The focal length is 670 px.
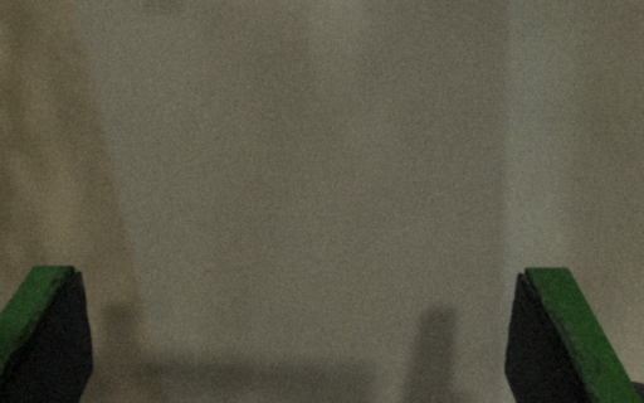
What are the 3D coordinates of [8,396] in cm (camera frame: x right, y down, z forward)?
(-4.1, 2.5, 8.7)

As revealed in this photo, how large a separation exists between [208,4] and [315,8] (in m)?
0.02

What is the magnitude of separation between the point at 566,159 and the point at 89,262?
0.392 ft

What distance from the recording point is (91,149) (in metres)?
0.16

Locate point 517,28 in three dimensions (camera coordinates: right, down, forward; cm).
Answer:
(4.3, -3.8, 14.7)

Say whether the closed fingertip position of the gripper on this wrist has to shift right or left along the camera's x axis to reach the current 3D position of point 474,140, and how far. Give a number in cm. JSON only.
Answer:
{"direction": "right", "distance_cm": 4.0}

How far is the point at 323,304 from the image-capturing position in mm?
174

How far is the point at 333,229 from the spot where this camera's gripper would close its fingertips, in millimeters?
41

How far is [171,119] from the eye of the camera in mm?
153

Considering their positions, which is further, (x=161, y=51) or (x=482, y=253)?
(x=482, y=253)

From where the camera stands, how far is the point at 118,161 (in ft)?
0.52

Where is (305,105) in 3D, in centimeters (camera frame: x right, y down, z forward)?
(-0.4, -2.2, 15.3)

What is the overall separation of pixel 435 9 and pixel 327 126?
0.04m

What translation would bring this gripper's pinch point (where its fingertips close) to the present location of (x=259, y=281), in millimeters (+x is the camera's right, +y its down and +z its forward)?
(-12, 4, 44)

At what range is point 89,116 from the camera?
15.3cm

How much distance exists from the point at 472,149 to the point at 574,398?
8.0 cm

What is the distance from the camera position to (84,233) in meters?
0.16

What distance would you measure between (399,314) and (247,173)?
2.18 inches

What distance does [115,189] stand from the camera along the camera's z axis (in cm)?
16.0

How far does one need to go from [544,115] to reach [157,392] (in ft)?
0.41

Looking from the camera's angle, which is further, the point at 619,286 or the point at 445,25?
the point at 619,286

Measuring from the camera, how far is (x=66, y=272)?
111 mm

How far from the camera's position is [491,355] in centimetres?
18.2

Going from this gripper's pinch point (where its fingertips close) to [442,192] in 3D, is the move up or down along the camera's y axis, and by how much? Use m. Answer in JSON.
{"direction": "up", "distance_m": 0.019}

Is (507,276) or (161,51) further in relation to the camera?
(507,276)
